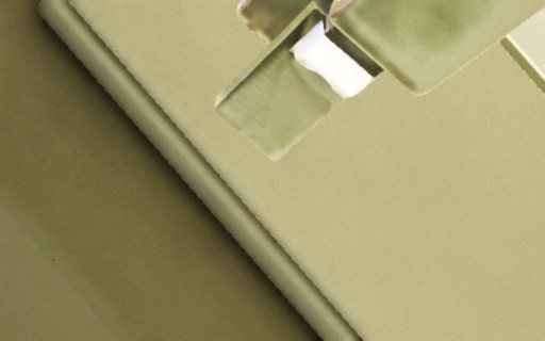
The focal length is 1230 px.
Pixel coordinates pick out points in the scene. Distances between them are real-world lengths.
The spot at (282, 77) lies at a distance from the spot at (47, 245) of about 17 centimetres.
The distance from the camera to the spot at (82, 37) is 48 centimetres.
The extra depth of the spot at (333, 162) over the spot at (282, 77) is 21 centimetres.
The range from the camera to the spot at (410, 194) is 53 centimetres.
